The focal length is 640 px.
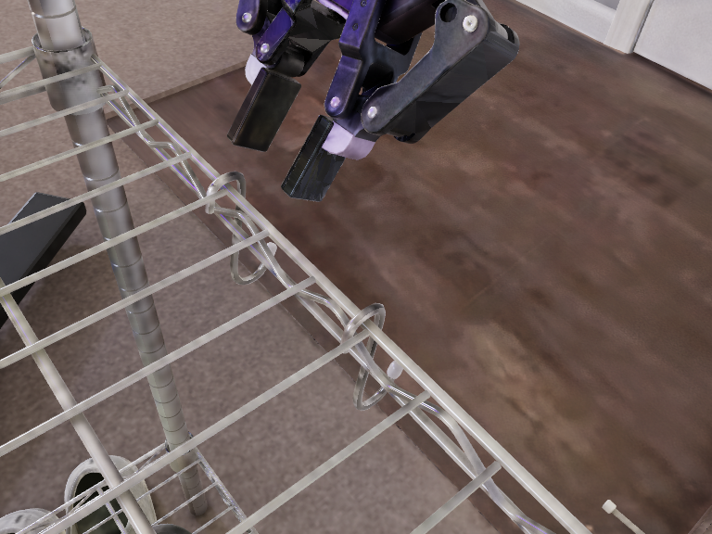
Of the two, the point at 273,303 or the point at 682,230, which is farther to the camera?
the point at 682,230

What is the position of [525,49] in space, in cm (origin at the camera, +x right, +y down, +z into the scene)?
(41.2, -53.0, 157.0)

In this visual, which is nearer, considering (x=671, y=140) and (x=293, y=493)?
(x=293, y=493)

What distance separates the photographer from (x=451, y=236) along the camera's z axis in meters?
1.107

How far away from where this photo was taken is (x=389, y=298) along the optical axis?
39.51 inches

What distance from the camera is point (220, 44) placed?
1.480 metres

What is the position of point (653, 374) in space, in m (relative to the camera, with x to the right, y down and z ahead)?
(0.433, 0.156, 0.938)

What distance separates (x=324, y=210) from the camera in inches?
44.56

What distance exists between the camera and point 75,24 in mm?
321

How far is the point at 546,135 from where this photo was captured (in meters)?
1.329

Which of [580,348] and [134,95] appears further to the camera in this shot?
[580,348]

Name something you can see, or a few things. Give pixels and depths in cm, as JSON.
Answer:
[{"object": "metal hook", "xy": [235, 174], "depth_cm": 26.9}, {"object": "wire shoe rack", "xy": [83, 108], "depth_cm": 30.1}]

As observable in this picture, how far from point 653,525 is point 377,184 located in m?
0.698

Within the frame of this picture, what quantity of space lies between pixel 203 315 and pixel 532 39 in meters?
1.134

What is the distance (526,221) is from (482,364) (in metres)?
0.333

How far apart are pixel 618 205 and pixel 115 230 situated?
3.318 ft

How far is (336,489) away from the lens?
78.3 cm

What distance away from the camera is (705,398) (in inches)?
36.02
